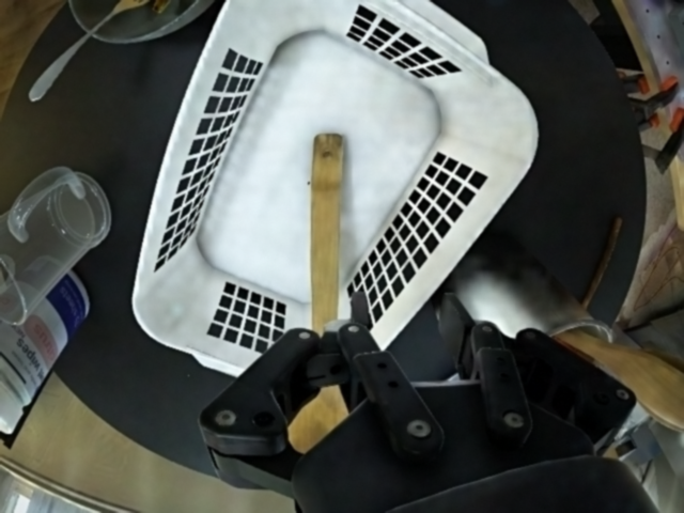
Pixel 397,4 closer than 20 centimetres to the lens?
yes

The white plastic basket at 254,172 closer than 20 centimetres to the lens?
no

The metal fork at 48,76 closer than 30 centimetres to the lens?
yes

The clear mug at 72,224 closer than 14 centimetres to the lens?
no

